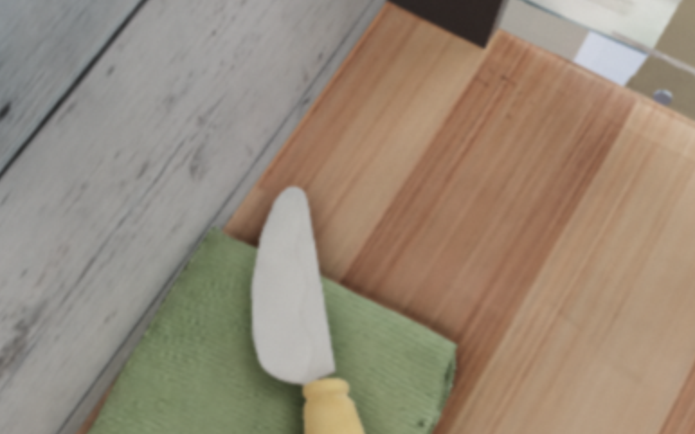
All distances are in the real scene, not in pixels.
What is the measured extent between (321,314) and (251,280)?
2.9 centimetres

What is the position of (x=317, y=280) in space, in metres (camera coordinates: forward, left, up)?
(0.231, 0.011, -0.023)

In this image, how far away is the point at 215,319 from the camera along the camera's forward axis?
228mm

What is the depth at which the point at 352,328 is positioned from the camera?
227mm

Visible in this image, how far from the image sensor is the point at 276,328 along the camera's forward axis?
22.1 cm

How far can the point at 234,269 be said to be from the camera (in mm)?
235

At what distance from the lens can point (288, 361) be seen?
21.6 cm

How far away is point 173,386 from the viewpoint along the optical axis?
21.9 centimetres

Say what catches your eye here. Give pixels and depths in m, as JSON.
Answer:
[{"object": "toy knife", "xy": [288, 292], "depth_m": 0.228}]

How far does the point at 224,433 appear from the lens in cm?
21.3

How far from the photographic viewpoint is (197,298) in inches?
9.08

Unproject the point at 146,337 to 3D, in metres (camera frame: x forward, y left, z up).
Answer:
(0.224, 0.071, -0.042)
